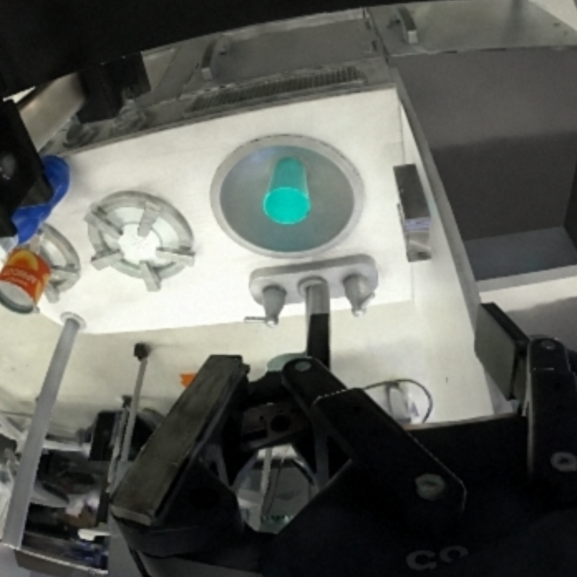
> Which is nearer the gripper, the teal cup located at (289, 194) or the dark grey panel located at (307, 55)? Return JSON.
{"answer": "teal cup"}
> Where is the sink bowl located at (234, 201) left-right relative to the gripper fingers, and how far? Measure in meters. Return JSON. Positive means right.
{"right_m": -0.131}
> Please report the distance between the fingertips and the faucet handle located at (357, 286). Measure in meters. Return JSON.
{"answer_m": 0.353}
